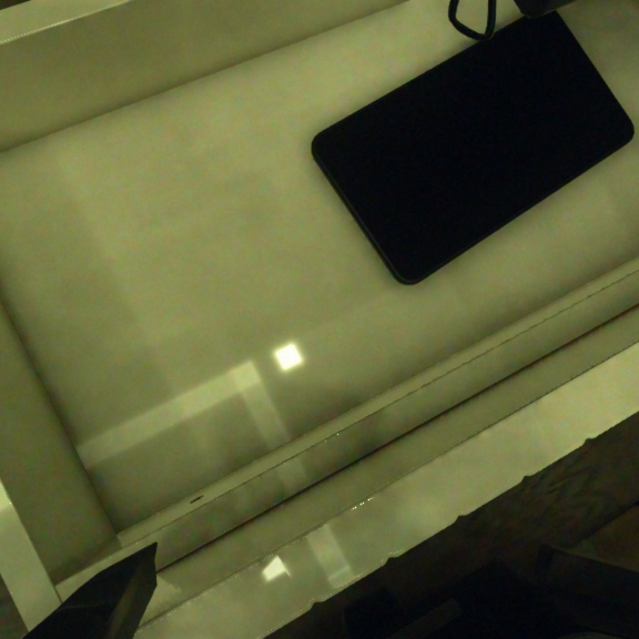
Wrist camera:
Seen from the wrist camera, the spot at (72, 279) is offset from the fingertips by fifteen centimetres left.
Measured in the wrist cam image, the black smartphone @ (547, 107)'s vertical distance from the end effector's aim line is ten centimetres up.
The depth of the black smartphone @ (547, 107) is twenty-nine centimetres.
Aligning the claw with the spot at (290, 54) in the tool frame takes five centimetres left and twelve centimetres up.
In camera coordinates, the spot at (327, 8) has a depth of twenty-six centimetres.
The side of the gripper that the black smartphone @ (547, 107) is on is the right.
